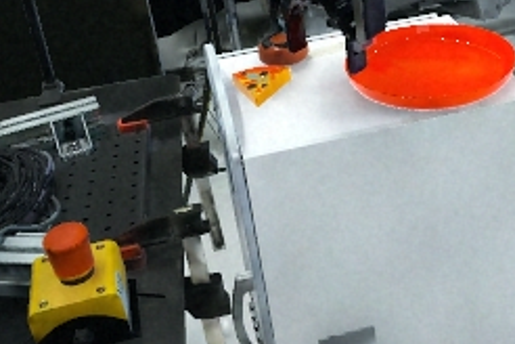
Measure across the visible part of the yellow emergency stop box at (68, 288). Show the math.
Real size ~ 8.3 cm
Edge pixels: (29, 299), (125, 273)
Size in pixels = sqrt((125 - 29)**2 + (299 - 273)**2) = 99 px
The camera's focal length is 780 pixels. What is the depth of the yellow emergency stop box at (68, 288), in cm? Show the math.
Distance = focal length * real size / size in pixels = 780 * 8.3 / 99 = 65.4 cm
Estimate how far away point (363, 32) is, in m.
0.706
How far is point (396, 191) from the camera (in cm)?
78.6
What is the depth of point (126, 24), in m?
2.237
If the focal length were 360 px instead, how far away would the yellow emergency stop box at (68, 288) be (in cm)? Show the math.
Distance = focal length * real size / size in pixels = 360 * 8.3 / 99 = 30.2 cm
